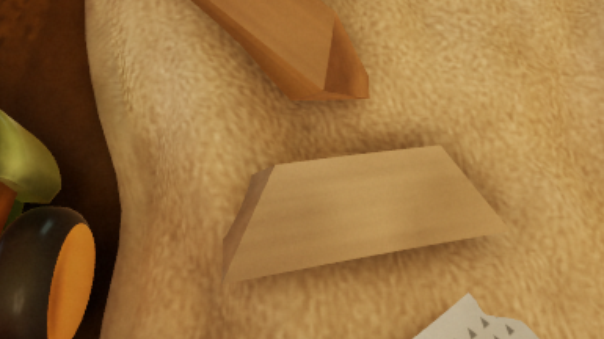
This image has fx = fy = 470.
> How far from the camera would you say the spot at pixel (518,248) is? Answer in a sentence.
The camera is 0.114 m from the spot at pixel (518,248).
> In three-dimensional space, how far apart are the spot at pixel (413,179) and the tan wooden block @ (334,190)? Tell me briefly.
Estimated: 0.017 m.
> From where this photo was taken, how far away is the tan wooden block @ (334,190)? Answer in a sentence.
Its depth is about 0.097 m.
